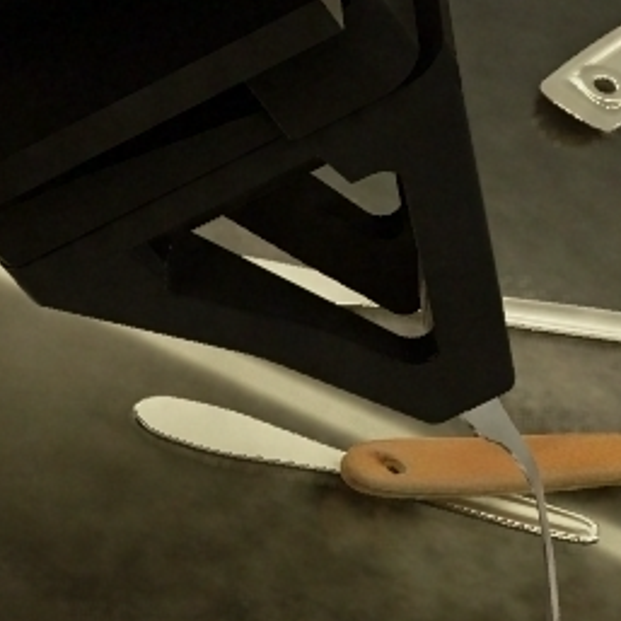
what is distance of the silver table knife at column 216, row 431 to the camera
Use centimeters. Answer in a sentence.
The camera is separated from the silver table knife at column 216, row 431 by 114.8 cm.
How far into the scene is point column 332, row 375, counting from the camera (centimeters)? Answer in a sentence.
The z-distance from the camera to point column 332, row 375 is 55.6 cm.
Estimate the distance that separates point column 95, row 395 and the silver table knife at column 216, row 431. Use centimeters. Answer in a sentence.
The distance separating point column 95, row 395 and the silver table knife at column 216, row 431 is roughly 3.7 cm.
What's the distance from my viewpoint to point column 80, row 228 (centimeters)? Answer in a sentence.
Relative to the camera, point column 80, row 228 sits at a depth of 51.4 cm.
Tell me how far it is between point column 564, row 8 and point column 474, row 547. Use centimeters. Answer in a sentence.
The distance from point column 564, row 8 to point column 474, row 547 is 28.3 cm.
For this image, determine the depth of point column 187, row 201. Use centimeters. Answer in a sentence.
The camera's distance to point column 187, row 201 comes out to 51.2 cm.
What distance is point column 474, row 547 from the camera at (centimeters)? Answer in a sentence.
Relative to the camera, point column 474, row 547 sits at a depth of 114.9 cm.
